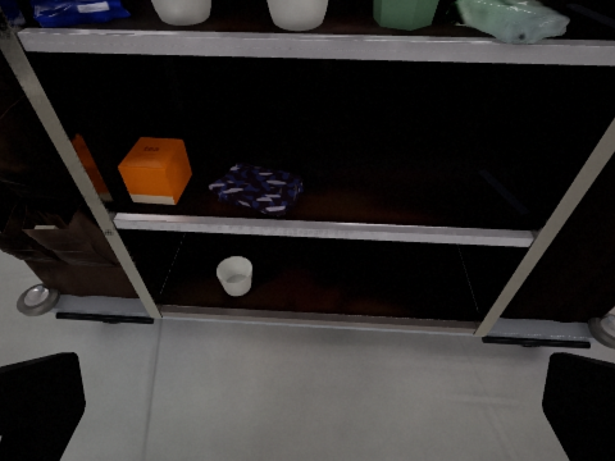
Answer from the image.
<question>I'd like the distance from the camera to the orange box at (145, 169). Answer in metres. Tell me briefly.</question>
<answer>Roughly 0.606 meters.</answer>
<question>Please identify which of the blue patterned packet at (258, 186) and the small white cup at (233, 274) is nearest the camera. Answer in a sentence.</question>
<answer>I'd say the blue patterned packet.</answer>
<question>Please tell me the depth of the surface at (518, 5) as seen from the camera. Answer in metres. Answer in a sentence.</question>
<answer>Its depth is about 0.396 meters.</answer>
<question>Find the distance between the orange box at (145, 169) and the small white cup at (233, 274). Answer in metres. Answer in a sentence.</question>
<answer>It's about 0.375 meters.</answer>
